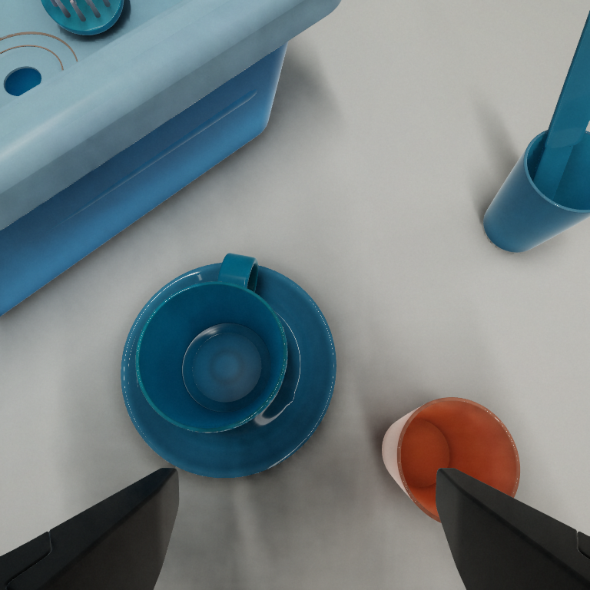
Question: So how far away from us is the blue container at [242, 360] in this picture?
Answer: 7.9 in

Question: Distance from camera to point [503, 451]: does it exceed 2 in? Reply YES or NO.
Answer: YES

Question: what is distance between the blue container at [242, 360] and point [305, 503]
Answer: 2.7 in

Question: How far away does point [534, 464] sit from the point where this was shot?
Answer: 7.6 in

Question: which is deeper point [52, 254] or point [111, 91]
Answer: point [52, 254]

